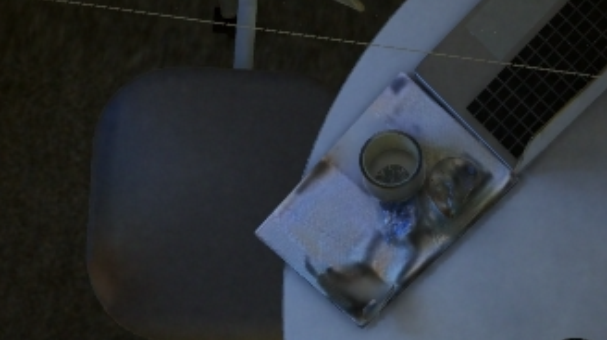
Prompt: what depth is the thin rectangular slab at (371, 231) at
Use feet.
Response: Around 14.8 ft.

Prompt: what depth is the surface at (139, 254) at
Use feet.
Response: Around 15.8 ft.

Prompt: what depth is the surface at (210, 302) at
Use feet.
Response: Around 15.7 ft.

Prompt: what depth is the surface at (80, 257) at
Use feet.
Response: Around 17.4 ft.

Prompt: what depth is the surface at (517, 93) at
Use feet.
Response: Around 14.9 ft.

